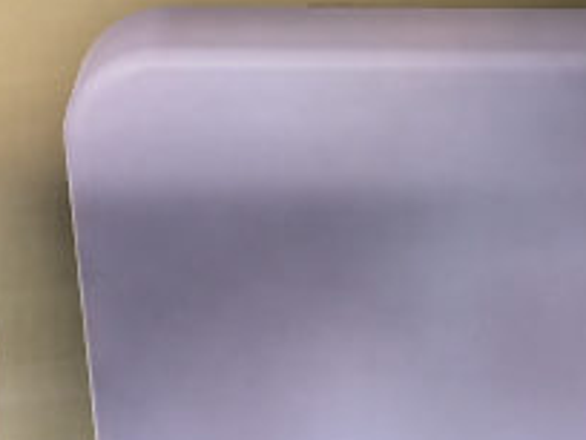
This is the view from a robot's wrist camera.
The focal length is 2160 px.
### I want to know how far the surface at (193, 254) is from the camera. A rough figure will do. Don't use digits.
nineteen centimetres

### Judging from the image, how far is the surface at (139, 369) from the surface at (415, 168)? A rough figure will do. Don't use digits.
three centimetres

### I'd like the distance from the camera to the surface at (478, 383). A rough figure will do. Don't use digits.
nineteen centimetres

